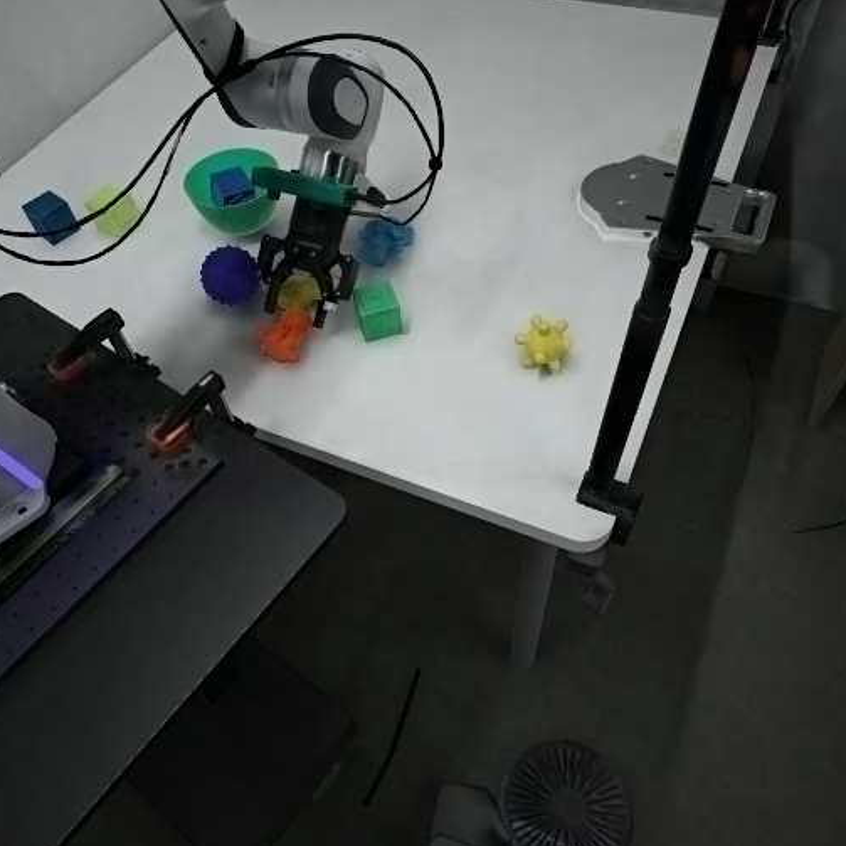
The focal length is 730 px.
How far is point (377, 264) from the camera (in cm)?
109.2
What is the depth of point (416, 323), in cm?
102.3
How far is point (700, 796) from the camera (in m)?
1.31
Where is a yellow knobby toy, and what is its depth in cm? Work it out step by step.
Position in the image: (545, 352)
Opposite edges: (514, 338), (571, 348)
Apparent size = sqrt((571 - 514)**2 + (348 - 338)**2) = 58 px
Actual size ~ 7.2 cm
Depth = focal length * actual size / apparent size = 730 * 7.2 / 58 = 90.6 cm
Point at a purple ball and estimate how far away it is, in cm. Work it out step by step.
Position in the image: (239, 280)
Opposite edges: (222, 247), (236, 304)
Apparent size = sqrt((236 - 222)**2 + (304 - 247)**2) = 59 px
Actual size ~ 8.0 cm
Depth = focal length * actual size / apparent size = 730 * 8.0 / 59 = 99.0 cm
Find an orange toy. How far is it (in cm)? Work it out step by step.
Position in the image: (285, 345)
Opposite edges: (271, 357), (290, 309)
Apparent size = sqrt((290 - 271)**2 + (357 - 309)**2) = 52 px
Actual size ~ 7.3 cm
Depth = focal length * actual size / apparent size = 730 * 7.3 / 52 = 102.5 cm
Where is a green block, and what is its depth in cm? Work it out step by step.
Position in the image: (384, 310)
Opposite edges: (371, 284), (384, 337)
Apparent size = sqrt((384 - 371)**2 + (337 - 284)**2) = 55 px
Actual size ~ 7.5 cm
Depth = focal length * actual size / apparent size = 730 * 7.5 / 55 = 99.5 cm
